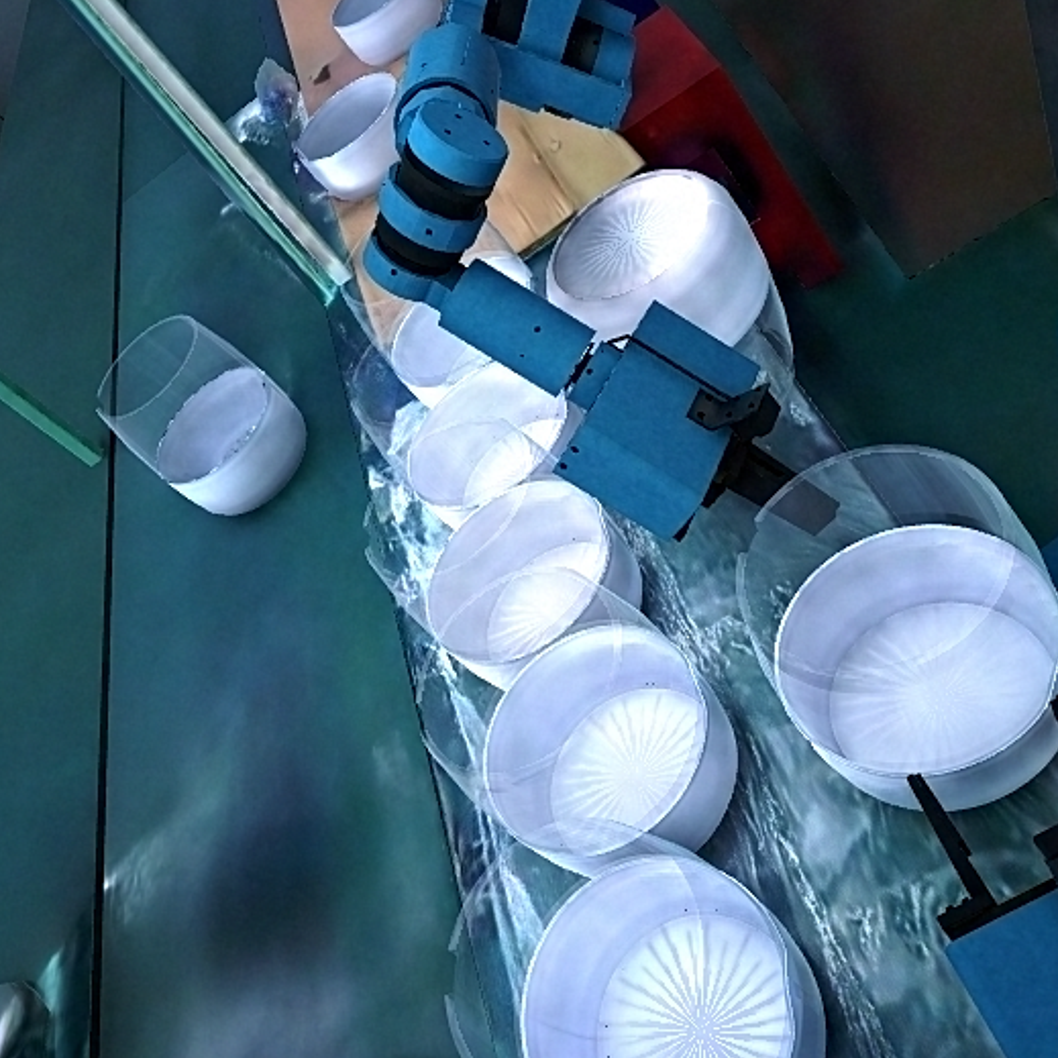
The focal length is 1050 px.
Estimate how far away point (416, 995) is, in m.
0.751
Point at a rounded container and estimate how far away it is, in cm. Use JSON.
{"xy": [883, 565], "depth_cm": 67.7}
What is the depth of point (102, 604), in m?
1.224
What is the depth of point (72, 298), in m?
1.781
